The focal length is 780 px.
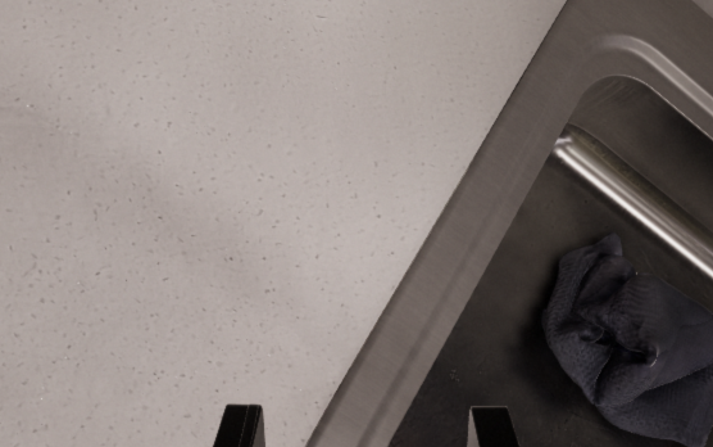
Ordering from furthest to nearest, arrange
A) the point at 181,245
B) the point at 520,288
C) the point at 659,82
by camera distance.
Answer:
the point at 520,288 > the point at 659,82 > the point at 181,245

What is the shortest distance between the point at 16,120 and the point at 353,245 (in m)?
0.224

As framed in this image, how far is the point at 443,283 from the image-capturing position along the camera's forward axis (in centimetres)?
54.4

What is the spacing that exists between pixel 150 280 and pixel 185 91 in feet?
0.417

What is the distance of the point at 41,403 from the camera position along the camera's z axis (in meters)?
0.449

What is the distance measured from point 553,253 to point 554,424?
0.159m

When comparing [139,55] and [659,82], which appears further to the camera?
[659,82]

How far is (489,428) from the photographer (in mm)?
139

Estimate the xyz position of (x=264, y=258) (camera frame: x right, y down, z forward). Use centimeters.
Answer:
(-6.0, 2.4, 51.2)

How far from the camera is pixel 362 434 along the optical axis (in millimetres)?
501

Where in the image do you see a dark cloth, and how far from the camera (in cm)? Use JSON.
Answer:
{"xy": [598, 315], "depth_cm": 68.7}

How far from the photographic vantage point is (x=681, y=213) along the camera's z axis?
2.497 feet

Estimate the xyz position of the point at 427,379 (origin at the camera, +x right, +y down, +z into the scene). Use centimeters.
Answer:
(6.1, 13.4, 66.2)

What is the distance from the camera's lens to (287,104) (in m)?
0.543

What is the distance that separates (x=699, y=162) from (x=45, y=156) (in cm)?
53.9

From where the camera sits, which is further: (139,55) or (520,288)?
(520,288)

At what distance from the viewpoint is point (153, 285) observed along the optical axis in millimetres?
485

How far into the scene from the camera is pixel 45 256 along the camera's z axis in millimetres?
469
